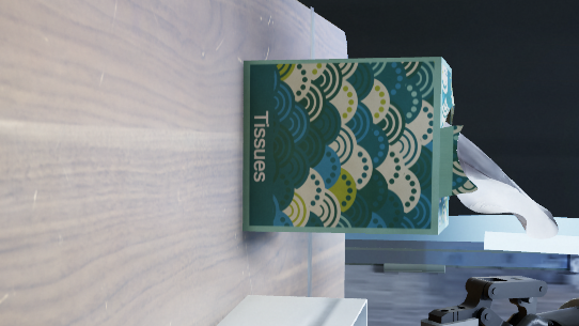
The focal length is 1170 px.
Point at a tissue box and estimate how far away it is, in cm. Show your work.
Location: (368, 139)
Edges: (242, 145), (456, 145)
Apparent size = 456 - 242 = 214 px
Real size: about 13.8 cm
Distance = focal length * real size / apparent size = 1170 * 13.8 / 214 = 75.4 cm
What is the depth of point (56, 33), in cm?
45.8
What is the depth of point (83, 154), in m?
0.49
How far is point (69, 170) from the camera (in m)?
0.48
